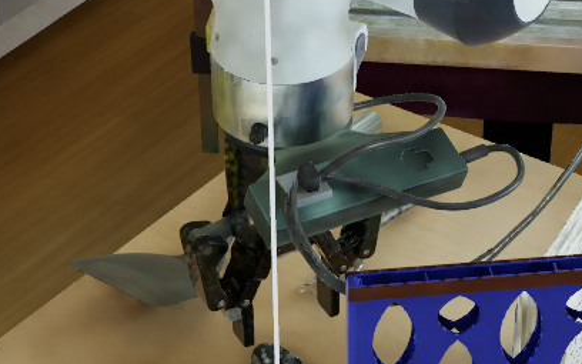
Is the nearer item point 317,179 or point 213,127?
point 317,179

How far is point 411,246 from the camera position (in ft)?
4.277

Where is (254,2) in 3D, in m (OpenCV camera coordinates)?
(-0.021, -0.102, 0.947)

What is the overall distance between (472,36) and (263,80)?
0.126 metres

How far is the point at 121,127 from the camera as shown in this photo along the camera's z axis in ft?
9.249

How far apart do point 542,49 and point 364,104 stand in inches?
21.95

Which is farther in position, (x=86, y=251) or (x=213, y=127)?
(x=86, y=251)

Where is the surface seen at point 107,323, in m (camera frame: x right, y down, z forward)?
(-0.136, 0.104, 1.232)

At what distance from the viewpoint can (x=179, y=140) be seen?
109.62 inches

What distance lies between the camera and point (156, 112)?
2858 millimetres

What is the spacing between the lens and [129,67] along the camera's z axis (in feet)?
9.777

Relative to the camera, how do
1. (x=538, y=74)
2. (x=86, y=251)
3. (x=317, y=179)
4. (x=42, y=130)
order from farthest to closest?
1. (x=42, y=130)
2. (x=86, y=251)
3. (x=538, y=74)
4. (x=317, y=179)

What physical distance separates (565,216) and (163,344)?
34.9 centimetres

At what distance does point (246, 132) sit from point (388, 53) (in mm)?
627

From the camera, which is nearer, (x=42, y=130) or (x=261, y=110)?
(x=261, y=110)

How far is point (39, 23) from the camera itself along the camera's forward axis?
295.6 centimetres

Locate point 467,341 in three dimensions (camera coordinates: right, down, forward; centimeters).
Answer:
(9.6, 8.7, 89.9)

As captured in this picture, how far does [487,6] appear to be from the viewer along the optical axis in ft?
3.136

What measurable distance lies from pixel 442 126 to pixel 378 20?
0.647 feet

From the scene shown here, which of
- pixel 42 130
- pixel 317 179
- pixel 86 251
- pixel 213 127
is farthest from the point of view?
pixel 42 130

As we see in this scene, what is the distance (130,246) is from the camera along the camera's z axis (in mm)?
1309

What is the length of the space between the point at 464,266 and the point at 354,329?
2.66 inches

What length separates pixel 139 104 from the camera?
9.441 ft
